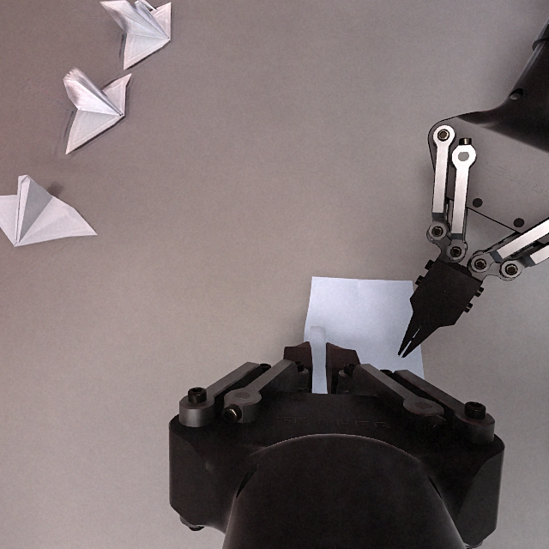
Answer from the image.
gripper lateral delta to the white folded paper located at (45, 220)	left 0.190 m
the white folded paper located at (45, 220) along-axis offset from fingertips	0.060 m
